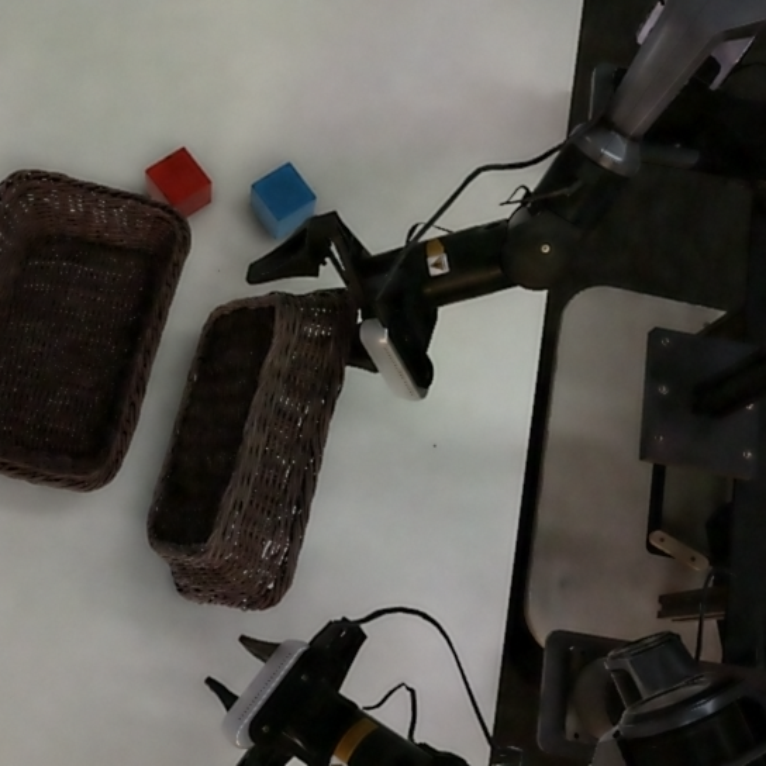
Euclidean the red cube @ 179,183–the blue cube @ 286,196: 4 in.
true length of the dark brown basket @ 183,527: 11 in.
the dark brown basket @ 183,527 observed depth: 36 in.
